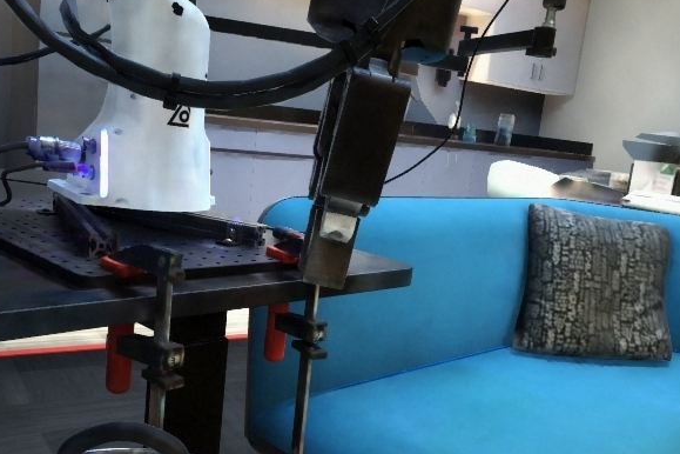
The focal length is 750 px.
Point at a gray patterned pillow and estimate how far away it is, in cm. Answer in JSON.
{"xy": [591, 311], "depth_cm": 170.9}
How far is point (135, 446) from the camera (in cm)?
203.6
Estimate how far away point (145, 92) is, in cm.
26.0
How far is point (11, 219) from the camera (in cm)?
93.9
